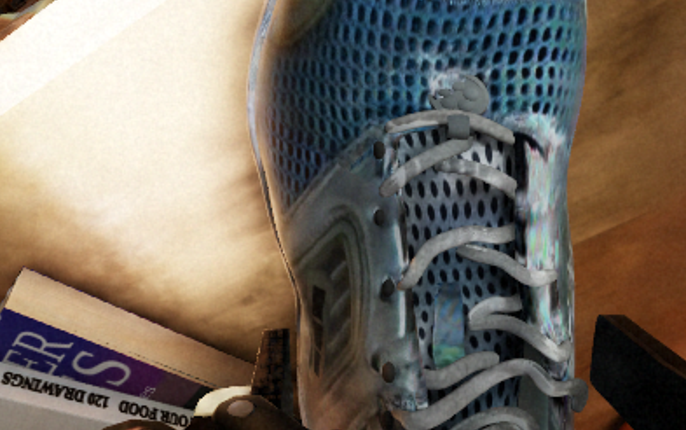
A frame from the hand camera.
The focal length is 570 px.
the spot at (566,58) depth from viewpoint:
151 mm
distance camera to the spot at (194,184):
222 mm
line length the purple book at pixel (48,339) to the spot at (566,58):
208 mm
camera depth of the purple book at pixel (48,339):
220 mm
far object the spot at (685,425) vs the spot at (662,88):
the spot at (662,88)
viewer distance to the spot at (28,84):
196 mm
